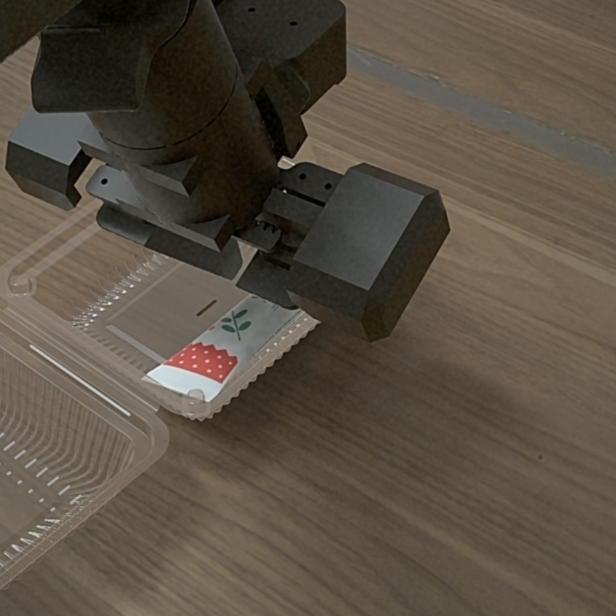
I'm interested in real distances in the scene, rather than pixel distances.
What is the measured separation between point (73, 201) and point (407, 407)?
6.92 inches

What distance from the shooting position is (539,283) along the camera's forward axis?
2.106 feet

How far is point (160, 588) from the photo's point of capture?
527 mm

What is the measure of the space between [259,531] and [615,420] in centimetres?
16.8

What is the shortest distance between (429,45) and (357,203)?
32.5cm

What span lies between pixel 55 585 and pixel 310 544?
0.350ft

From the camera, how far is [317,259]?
1.585 feet

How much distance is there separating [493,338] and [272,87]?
0.193 meters

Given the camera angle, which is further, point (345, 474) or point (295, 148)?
point (345, 474)

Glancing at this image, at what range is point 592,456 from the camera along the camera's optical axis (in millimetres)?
567

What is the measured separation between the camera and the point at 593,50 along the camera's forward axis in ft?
2.552

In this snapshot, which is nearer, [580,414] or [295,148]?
[295,148]

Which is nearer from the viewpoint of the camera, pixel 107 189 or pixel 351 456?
pixel 107 189

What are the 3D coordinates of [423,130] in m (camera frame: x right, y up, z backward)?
(0.065, 0.100, -0.730)

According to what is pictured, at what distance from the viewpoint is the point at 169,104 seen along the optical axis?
17.08 inches

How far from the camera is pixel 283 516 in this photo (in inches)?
21.65

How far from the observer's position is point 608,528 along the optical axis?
1.772 feet

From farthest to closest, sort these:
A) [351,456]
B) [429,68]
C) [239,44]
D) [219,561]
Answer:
[429,68] > [351,456] > [219,561] > [239,44]

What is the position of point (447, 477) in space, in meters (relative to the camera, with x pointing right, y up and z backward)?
(0.060, -0.073, -0.561)

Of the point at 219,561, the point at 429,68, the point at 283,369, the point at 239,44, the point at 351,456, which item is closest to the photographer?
the point at 239,44

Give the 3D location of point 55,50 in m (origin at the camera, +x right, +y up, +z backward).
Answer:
(-0.077, 0.079, -0.397)

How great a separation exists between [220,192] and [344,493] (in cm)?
15.1

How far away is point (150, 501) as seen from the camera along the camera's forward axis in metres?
0.558
